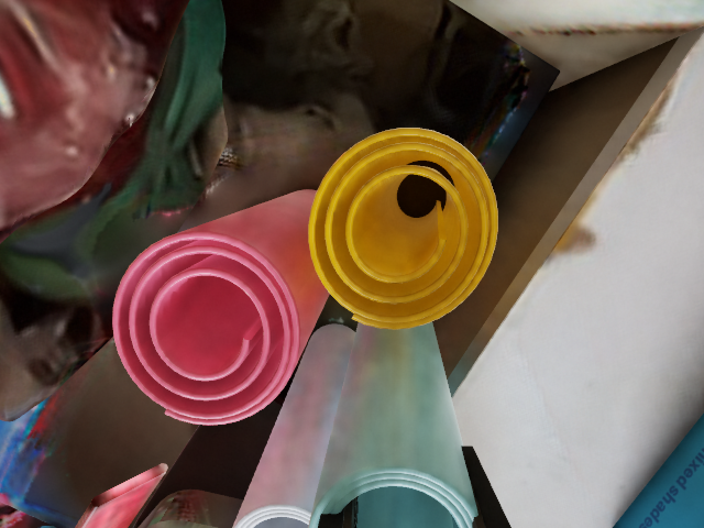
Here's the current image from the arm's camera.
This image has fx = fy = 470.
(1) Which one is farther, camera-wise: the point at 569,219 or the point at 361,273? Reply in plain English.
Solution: For the point at 569,219 versus the point at 361,273, the deeper object is the point at 569,219.
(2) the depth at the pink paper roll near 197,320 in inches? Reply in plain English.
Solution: The range from the camera to the pink paper roll near 197,320 is 7 in.
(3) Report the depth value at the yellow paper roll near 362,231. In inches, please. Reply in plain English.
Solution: As far as I can tell, the yellow paper roll near 362,231 is 7 in from the camera.
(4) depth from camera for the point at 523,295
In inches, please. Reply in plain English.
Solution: Along the camera's viewing axis, the point at 523,295 is 9 in out.
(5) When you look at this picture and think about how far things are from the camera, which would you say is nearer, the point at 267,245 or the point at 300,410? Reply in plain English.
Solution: Between the point at 267,245 and the point at 300,410, the one more in the foreground is the point at 267,245.
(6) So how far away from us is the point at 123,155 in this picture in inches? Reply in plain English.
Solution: The point at 123,155 has a depth from the camera of 9 in.
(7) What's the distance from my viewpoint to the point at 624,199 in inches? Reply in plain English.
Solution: From the lens, the point at 624,199 is about 8 in away.
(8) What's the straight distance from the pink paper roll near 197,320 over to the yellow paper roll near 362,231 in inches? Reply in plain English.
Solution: Measured in 3D, the distance from the pink paper roll near 197,320 to the yellow paper roll near 362,231 is 3 in.
